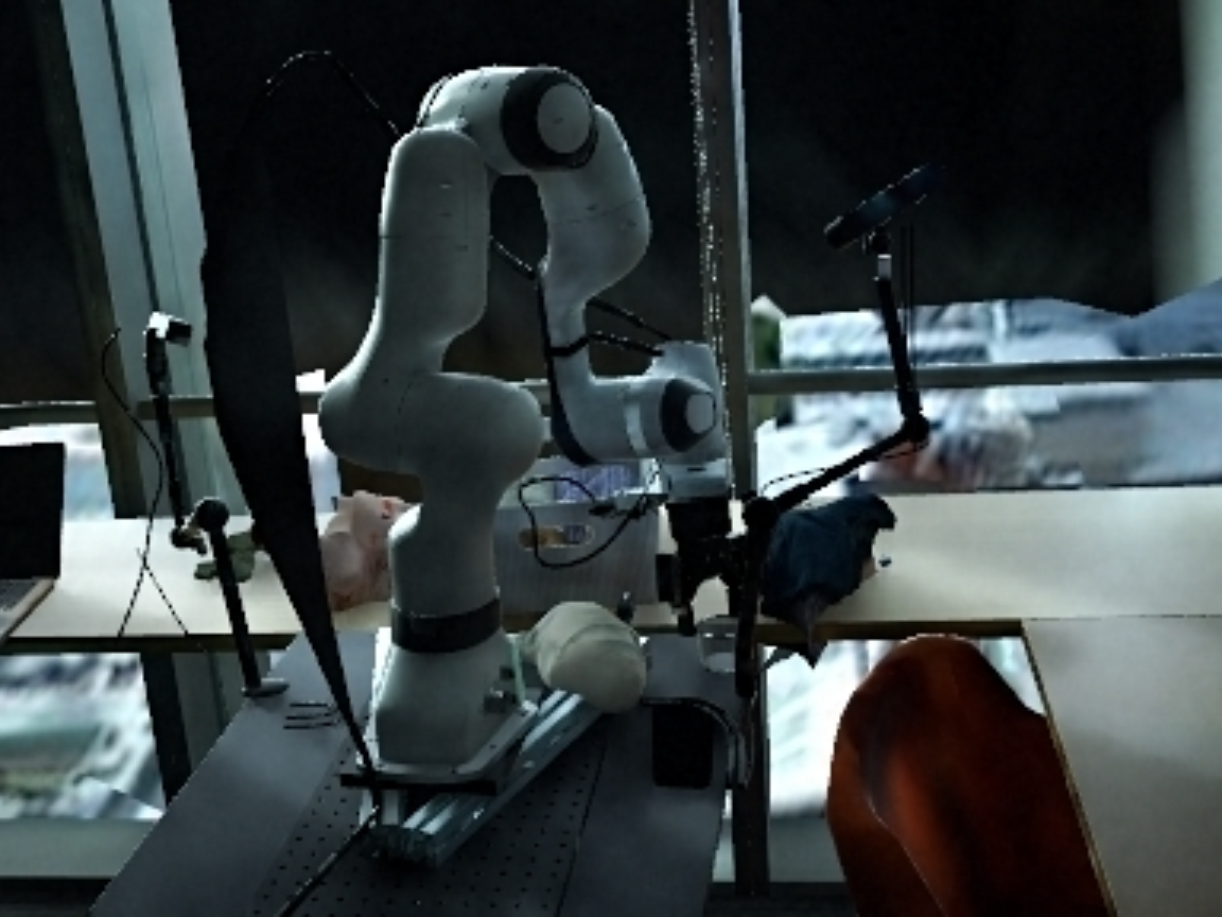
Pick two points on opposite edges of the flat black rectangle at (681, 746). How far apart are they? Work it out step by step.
True size ~ 6.6 cm
Edge pixels: (652, 746), (712, 746)
Apparent size = 712 - 652 = 60 px
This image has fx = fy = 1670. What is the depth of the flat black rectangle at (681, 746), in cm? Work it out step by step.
Depth = focal length * true size / apparent size = 1670 * 6.6 / 60 = 183.7 cm
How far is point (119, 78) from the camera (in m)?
2.735
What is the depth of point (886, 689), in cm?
190.6
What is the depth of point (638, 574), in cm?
223.0
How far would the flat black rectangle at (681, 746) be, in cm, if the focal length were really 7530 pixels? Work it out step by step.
Depth = focal length * true size / apparent size = 7530 * 6.6 / 60 = 828.3 cm
